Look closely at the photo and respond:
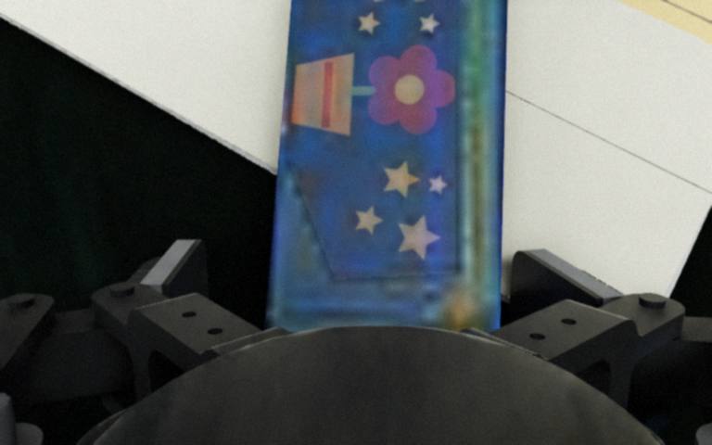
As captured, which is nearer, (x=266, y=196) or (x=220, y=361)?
(x=220, y=361)

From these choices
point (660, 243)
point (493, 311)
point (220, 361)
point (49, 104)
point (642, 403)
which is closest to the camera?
point (220, 361)

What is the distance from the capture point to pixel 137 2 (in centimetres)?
20.3

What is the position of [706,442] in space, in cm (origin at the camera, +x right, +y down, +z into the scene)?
(5.3, 3.3, 10.4)

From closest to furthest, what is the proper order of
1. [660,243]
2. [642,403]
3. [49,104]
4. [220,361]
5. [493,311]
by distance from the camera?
[220,361] < [642,403] < [493,311] < [660,243] < [49,104]

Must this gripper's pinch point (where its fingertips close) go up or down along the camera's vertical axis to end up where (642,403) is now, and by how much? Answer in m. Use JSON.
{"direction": "down", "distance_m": 0.023}

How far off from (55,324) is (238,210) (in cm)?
6.9

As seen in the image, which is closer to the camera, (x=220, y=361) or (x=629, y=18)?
(x=220, y=361)

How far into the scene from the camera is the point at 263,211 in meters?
0.197

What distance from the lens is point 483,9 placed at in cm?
16.9

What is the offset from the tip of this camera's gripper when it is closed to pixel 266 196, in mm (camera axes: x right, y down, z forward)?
(-28, -20, 4)

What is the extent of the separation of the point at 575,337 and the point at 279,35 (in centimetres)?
12.9

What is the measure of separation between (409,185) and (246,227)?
5.6 centimetres

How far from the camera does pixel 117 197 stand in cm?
19.9

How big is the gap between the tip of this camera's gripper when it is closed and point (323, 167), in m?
0.041

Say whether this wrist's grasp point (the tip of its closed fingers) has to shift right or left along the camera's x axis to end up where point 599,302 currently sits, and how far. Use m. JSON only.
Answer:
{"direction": "right", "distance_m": 0.048}

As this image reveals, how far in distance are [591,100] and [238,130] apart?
9.9 centimetres

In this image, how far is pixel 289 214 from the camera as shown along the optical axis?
0.532ft

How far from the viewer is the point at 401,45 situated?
0.552ft

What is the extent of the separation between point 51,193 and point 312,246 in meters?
0.088

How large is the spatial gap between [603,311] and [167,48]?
14.3 centimetres

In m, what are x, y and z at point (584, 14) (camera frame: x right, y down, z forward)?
(0.065, -0.059, 0.197)

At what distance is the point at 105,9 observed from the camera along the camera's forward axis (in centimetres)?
20.3

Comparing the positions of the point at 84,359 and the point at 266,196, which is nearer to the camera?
the point at 84,359

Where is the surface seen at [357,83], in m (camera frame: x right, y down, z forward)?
(0.000, -0.034, 0.167)

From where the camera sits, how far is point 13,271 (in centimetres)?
19.5

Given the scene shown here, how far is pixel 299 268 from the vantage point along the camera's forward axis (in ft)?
0.525
